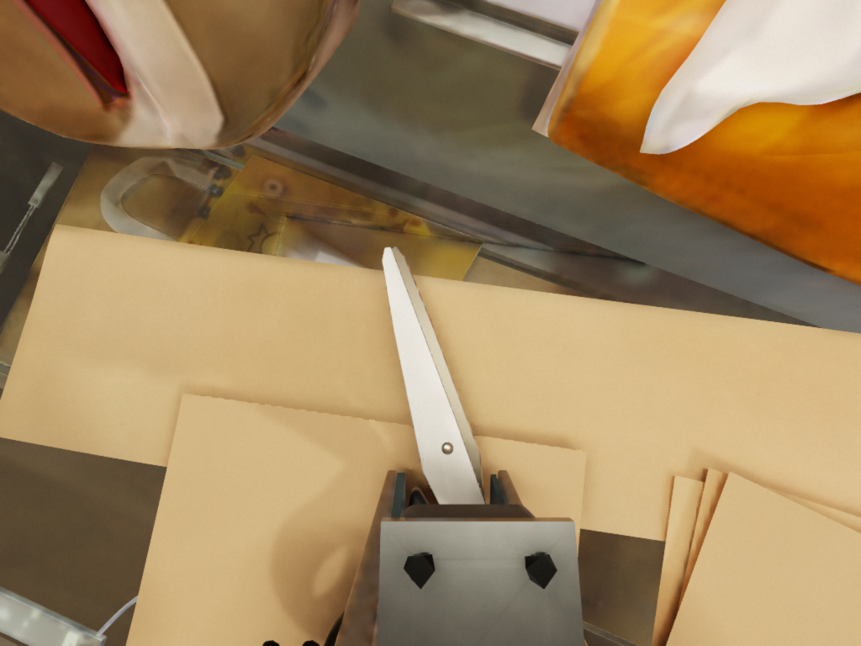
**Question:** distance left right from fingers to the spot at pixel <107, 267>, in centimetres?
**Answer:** Left by 16.9 cm.

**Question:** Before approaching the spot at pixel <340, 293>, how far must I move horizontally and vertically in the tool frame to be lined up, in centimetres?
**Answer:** Left by 5.1 cm, up by 7.4 cm.

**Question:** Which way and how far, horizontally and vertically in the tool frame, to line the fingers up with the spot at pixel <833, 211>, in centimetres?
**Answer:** Right by 14.7 cm, up by 10.9 cm.

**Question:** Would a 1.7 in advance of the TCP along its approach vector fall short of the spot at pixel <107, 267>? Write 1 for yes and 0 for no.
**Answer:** 1

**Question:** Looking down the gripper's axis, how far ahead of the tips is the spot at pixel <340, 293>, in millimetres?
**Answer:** 53 mm.

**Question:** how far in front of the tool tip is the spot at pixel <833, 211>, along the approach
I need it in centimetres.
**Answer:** 1.6 cm.

